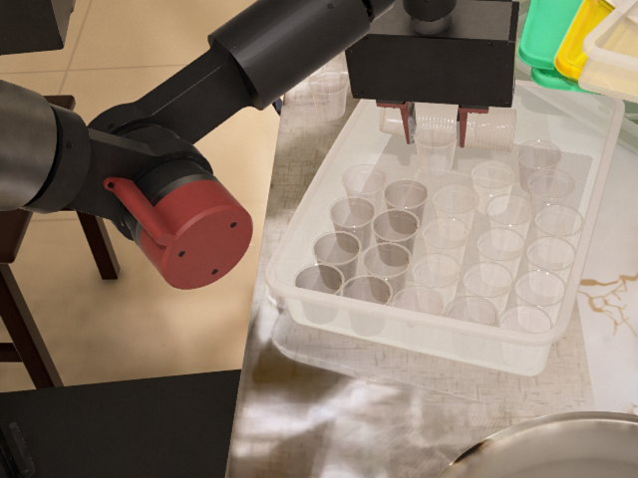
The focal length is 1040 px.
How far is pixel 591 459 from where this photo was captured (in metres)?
0.69

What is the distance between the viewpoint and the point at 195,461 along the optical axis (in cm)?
141.7

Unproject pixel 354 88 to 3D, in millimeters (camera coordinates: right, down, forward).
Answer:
(31, -132, 908)

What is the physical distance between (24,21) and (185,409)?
2.994 ft

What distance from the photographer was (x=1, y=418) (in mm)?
1492

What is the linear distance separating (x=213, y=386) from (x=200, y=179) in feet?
3.09

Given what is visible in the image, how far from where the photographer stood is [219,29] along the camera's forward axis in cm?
66.7

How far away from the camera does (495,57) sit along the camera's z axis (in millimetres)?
839

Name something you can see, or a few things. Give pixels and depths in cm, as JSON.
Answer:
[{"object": "clear plastic cup", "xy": [438, 148], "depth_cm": 96.8}]

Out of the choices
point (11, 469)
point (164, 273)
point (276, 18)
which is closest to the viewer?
point (164, 273)

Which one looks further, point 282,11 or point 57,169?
point 282,11

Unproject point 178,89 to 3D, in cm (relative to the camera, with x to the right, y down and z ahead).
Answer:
(-8.8, -9.4, 65.3)

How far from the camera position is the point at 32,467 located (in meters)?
1.35

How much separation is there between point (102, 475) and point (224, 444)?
170mm

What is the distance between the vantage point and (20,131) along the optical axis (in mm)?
517

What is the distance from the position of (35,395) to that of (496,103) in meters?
0.91

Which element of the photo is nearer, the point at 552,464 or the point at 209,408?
the point at 552,464

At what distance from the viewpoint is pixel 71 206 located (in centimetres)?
59.4
